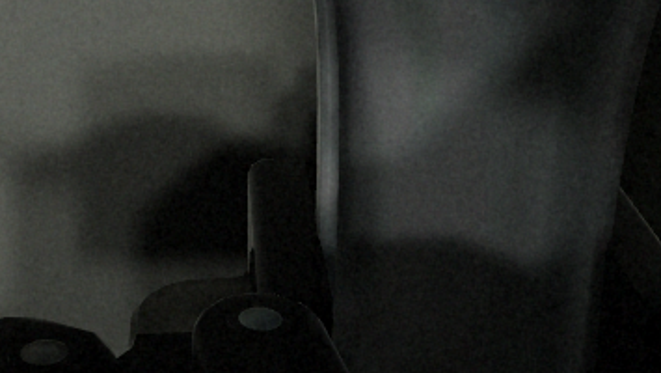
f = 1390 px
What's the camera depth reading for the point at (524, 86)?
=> Estimated at 15.1 centimetres.
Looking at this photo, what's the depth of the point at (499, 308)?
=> Roughly 15.7 centimetres.
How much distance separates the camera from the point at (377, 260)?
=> 15.3 centimetres.
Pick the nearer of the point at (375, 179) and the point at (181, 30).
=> Closer: the point at (375, 179)
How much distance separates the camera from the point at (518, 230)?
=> The point at (518, 230) sits about 15.5 centimetres away.
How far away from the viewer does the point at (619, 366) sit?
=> It's about 14.3 centimetres away.
